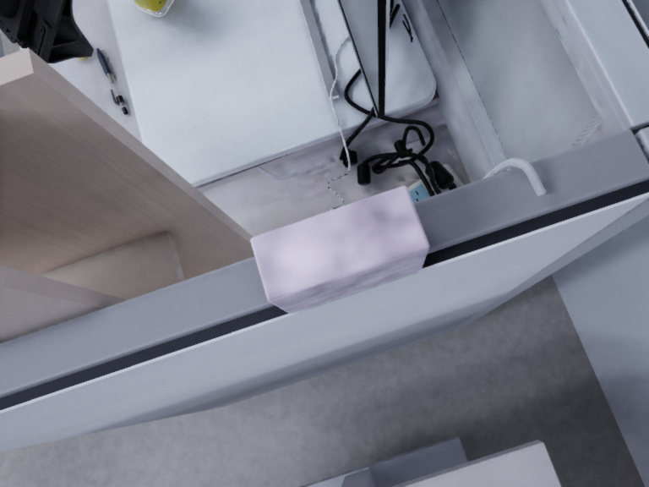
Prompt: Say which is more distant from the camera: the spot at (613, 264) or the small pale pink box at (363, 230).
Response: spot at (613, 264)

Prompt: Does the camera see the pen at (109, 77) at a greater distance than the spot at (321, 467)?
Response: No.

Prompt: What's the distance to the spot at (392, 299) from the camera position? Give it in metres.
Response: 0.44

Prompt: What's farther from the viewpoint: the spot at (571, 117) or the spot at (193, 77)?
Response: spot at (193, 77)

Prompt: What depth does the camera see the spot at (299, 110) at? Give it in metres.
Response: 0.80

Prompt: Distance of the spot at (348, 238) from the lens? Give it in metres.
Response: 0.29

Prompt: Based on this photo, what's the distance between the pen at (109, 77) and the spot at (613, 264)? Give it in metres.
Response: 1.04

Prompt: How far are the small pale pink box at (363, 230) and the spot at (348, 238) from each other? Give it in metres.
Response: 0.01

